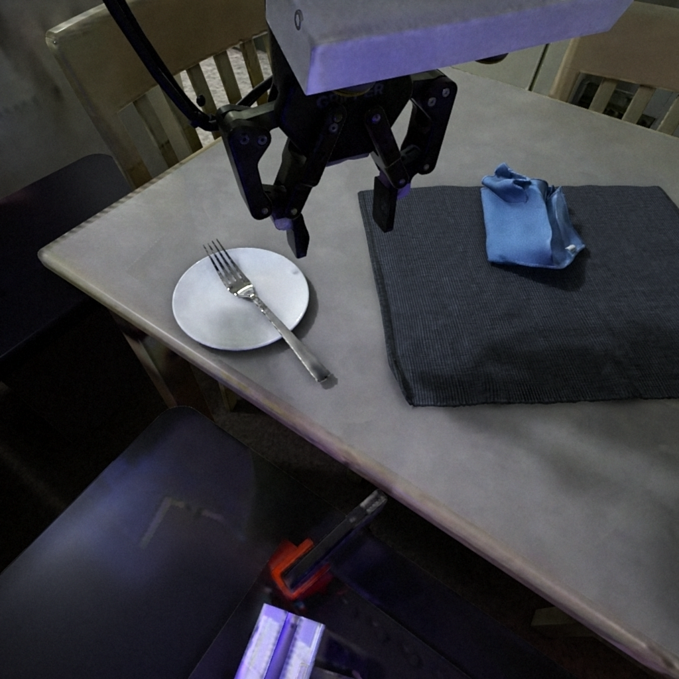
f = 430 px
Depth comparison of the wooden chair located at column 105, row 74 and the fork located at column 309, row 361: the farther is the wooden chair.
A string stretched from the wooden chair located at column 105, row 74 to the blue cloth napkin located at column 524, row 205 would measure 21.8 in.
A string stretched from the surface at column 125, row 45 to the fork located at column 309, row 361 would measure 20.4 in.
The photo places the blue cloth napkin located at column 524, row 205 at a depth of 19.3 in.
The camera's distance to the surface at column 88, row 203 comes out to 39.8 in.
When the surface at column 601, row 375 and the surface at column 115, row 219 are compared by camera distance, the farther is the surface at column 115, row 219.
